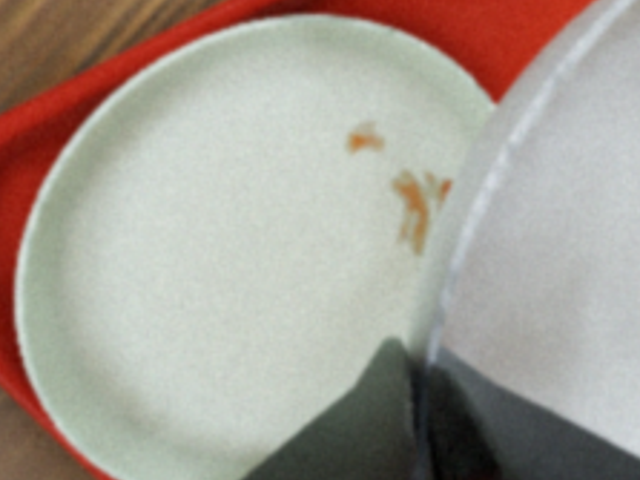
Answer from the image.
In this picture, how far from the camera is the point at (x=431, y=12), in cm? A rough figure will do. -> Around 19 cm
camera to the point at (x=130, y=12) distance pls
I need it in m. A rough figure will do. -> Around 0.17 m
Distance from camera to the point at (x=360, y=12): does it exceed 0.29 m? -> No
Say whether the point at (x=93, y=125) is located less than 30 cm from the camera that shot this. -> Yes
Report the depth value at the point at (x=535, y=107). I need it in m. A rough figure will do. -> Around 0.08 m
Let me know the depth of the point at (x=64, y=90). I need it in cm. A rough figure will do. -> Around 15 cm
